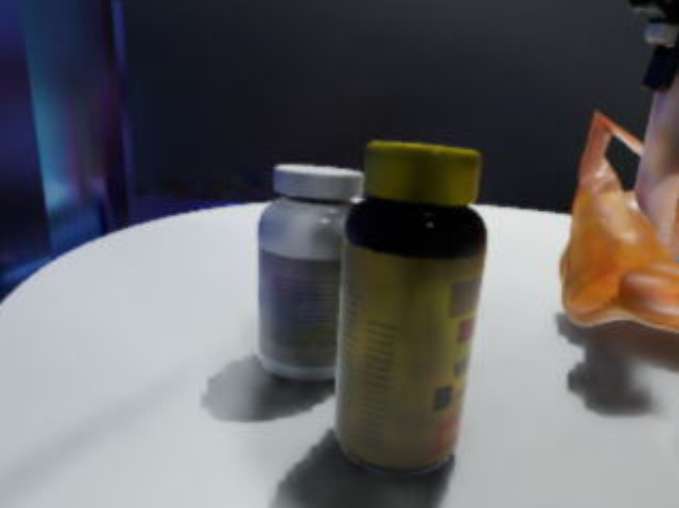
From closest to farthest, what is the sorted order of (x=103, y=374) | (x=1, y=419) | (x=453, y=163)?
(x=453, y=163) < (x=1, y=419) < (x=103, y=374)

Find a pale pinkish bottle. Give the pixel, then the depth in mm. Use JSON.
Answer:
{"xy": [673, 112], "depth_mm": 260}

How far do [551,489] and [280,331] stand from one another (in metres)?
0.128

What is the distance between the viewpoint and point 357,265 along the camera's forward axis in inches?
5.57

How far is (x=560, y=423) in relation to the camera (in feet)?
0.594

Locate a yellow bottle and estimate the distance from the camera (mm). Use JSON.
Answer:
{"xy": [402, 278], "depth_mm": 133}

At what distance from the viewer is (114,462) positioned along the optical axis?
0.162 meters

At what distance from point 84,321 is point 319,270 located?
15.7 centimetres

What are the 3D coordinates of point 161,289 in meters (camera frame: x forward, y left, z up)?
(0.329, 0.120, -0.025)

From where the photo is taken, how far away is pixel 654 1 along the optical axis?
240mm

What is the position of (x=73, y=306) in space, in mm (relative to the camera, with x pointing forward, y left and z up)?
(294, 157, -33)

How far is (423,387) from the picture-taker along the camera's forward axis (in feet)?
0.463

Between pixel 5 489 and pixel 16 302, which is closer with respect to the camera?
pixel 5 489

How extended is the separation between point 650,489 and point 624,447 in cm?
2.4

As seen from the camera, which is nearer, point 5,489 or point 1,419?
point 5,489

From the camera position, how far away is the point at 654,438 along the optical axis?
0.171 meters

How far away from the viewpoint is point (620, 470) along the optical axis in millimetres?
153

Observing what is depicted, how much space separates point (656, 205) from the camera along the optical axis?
26.9cm

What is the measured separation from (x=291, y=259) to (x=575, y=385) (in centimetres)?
15.7

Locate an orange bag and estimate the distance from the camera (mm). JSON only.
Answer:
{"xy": [613, 261], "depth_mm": 264}
